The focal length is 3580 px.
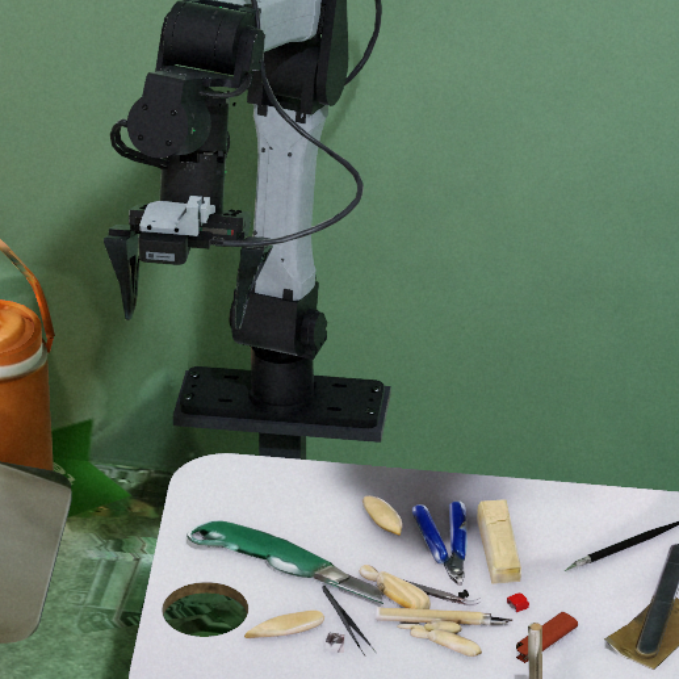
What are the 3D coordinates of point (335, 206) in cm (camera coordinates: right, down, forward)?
(-0.4, -13.7, 368.3)

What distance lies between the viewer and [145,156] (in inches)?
124.09

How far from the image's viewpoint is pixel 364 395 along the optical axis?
358.6 centimetres

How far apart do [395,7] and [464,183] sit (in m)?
0.21

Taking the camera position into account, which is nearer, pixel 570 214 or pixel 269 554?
pixel 269 554

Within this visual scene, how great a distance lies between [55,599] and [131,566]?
0.311ft

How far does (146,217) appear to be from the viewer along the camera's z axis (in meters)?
3.12

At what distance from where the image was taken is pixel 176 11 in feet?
10.35

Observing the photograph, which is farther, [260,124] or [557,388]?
[557,388]

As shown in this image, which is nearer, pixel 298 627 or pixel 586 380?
pixel 298 627

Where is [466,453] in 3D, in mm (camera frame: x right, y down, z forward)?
(136, 122, 3828)

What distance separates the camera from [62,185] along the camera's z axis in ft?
12.26

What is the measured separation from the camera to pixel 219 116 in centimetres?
316.0

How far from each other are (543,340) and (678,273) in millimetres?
170

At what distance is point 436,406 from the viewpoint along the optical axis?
3.80 meters

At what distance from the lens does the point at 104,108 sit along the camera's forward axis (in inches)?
144.52

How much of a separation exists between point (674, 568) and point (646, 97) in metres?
0.48
